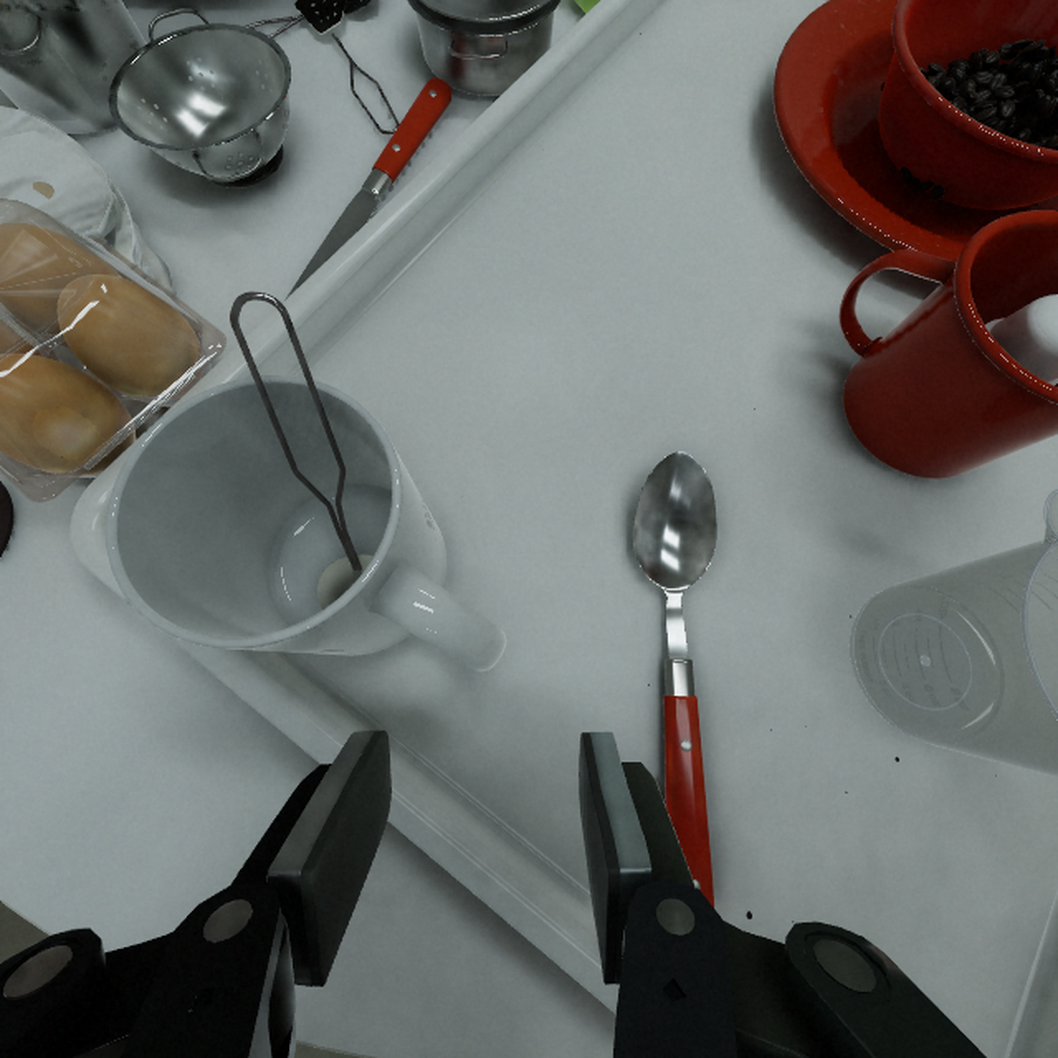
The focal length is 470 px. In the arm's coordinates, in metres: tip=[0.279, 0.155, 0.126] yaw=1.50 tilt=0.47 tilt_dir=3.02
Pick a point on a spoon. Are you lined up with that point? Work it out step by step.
Spoon: pixel (667, 513)
Spot straight below the gripper: (501, 714)
Gap right in the picture ≈ 0.079 m
Gap up in the picture ≈ 0.092 m
Picture right, in the arm's axes = (cos(yaw), sin(yaw)) = (cos(1.50), sin(1.50)) = (0.071, 0.997)
Picture up, in the arm's axes = (-sin(yaw), cos(yaw)) = (-0.997, 0.071)
Move = gap right × picture right + gap up × picture up = 0.079 × (0.071, 0.997) + 0.092 × (-0.997, 0.071) = (-0.086, 0.085) m
New position = tip + move = (0.279, 0.155) + (-0.086, 0.085) = (0.193, 0.240) m
Length of the move = √((-0.086)² + 0.085²) = 0.121 m
Lined up (within 0.02 m)? 0.121 ≥ 0.02, so no
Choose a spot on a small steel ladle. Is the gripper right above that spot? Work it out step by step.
Small steel ladle: pixel (339, 579)
Spot straight below the gripper: (501, 714)
Gap right in the picture ≈ -0.069 m
Gap up in the picture ≈ 0.057 m
Picture right, in the arm's axes = (cos(yaw), sin(yaw)) = (cos(1.50), sin(1.50)) = (0.071, 0.997)
Picture up, in the arm's axes = (-sin(yaw), cos(yaw)) = (-0.997, 0.071)
Move = gap right × picture right + gap up × picture up = -0.069 × (0.071, 0.997) + 0.057 × (-0.997, 0.071) = (-0.062, -0.065) m
New position = tip + move = (0.279, 0.155) + (-0.062, -0.065) = (0.217, 0.090) m
Length of the move = √((-0.062)² + (-0.065)²) = 0.090 m
Lined up (within 0.02 m)? 0.090 ≥ 0.02, so no
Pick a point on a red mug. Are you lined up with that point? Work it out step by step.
Red mug: pixel (966, 394)
Spot straight below the gripper: (501, 714)
Gap right in the picture ≈ 0.188 m
Gap up in the picture ≈ 0.126 m
Picture right, in the arm's axes = (cos(yaw), sin(yaw)) = (cos(1.50), sin(1.50)) = (0.071, 0.997)
Picture up, in the arm's axes = (-sin(yaw), cos(yaw)) = (-0.997, 0.071)
Move = gap right × picture right + gap up × picture up = 0.188 × (0.071, 0.997) + 0.126 × (-0.997, 0.071) = (-0.112, 0.196) m
New position = tip + move = (0.279, 0.155) + (-0.112, 0.196) = (0.167, 0.351) m
Length of the move = √((-0.112)² + 0.196²) = 0.226 m
Lined up (within 0.02 m)? 0.226 ≥ 0.02, so no
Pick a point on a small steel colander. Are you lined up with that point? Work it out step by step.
Small steel colander: pixel (237, 98)
Spot straight below the gripper: (501, 714)
Gap right in the picture ≈ -0.169 m
Gap up in the picture ≈ 0.361 m
Picture right, in the arm's axes = (cos(yaw), sin(yaw)) = (cos(1.50), sin(1.50)) = (0.071, 0.997)
Picture up, in the arm's axes = (-sin(yaw), cos(yaw)) = (-0.997, 0.071)
Move = gap right × picture right + gap up × picture up = -0.169 × (0.071, 0.997) + 0.361 × (-0.997, 0.071) = (-0.372, -0.143) m
New position = tip + move = (0.279, 0.155) + (-0.372, -0.143) = (-0.093, 0.012) m
Length of the move = √((-0.372)² + (-0.143)²) = 0.399 m
Lined up (within 0.02 m)? 0.399 ≥ 0.02, so no
